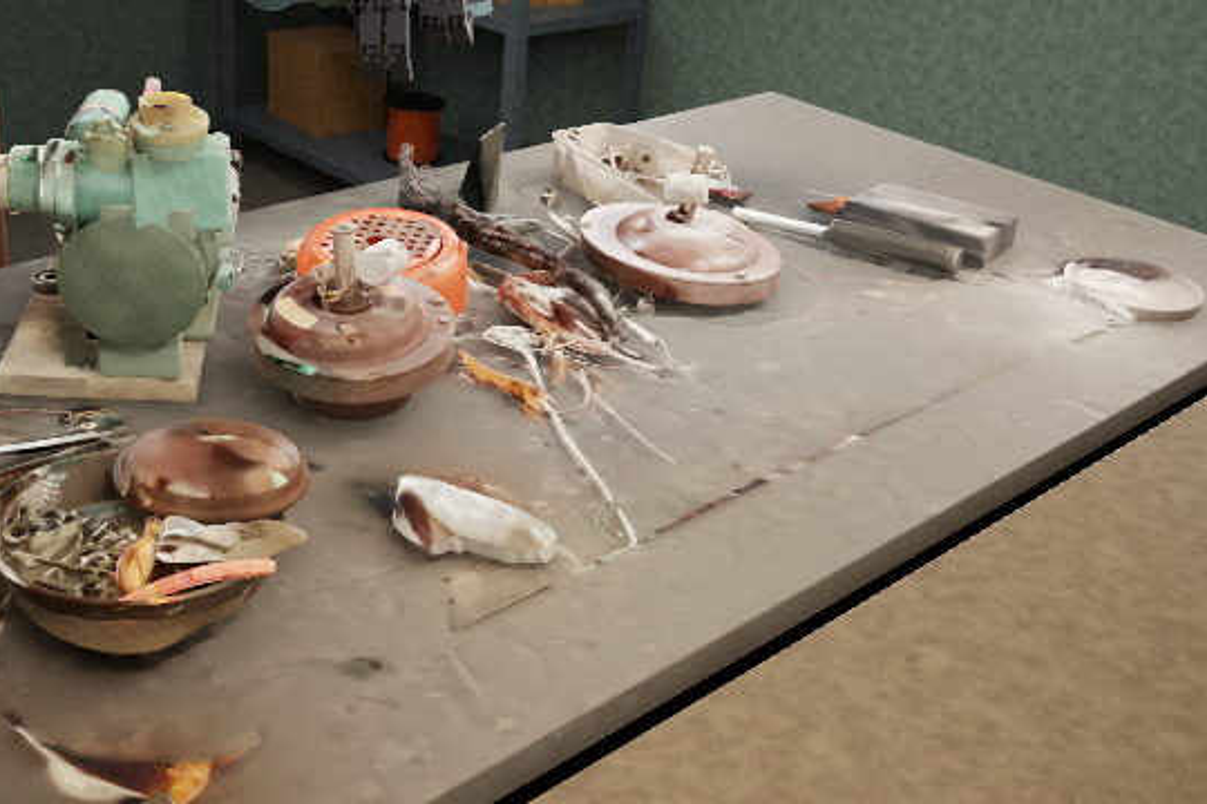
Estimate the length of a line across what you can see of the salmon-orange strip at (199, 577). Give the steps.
Actual size ≈ 8.4 cm
Edges: (130, 592), (274, 562)
Size in pixels = √((274 − 130)² + (592 − 562)²) = 147 px
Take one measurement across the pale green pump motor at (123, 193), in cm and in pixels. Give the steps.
Actual size ≈ 20.1 cm
Edges: (72, 118), (214, 328)
Size in pixels = √((214 − 72)² + (328 − 118)²) = 254 px
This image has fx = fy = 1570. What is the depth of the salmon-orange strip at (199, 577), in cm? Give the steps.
Distance = focal length × actual size ÷ size in pixels = 1570 × 8.4 ÷ 147 = 89.7 cm
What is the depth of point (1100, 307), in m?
1.558
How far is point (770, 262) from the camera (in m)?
1.512
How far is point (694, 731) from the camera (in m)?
0.934
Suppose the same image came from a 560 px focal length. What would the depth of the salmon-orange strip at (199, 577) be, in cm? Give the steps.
Distance = focal length × actual size ÷ size in pixels = 560 × 8.4 ÷ 147 = 32.0 cm
